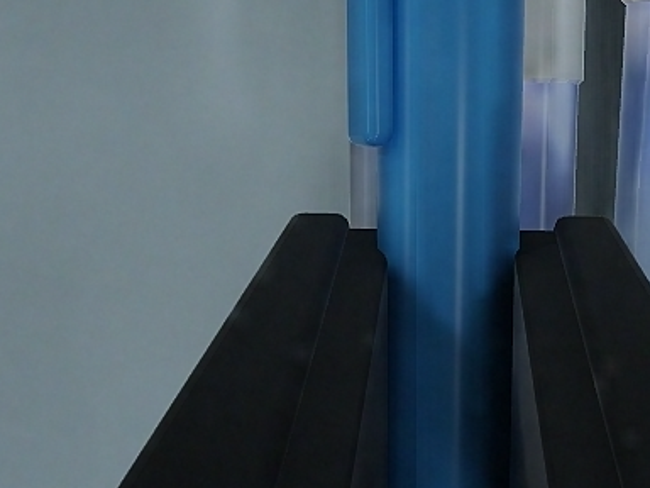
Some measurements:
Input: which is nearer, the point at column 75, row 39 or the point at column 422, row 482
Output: The point at column 422, row 482
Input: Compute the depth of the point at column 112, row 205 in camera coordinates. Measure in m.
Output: Roughly 0.166 m
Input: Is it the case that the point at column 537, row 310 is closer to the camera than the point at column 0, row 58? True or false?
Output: True
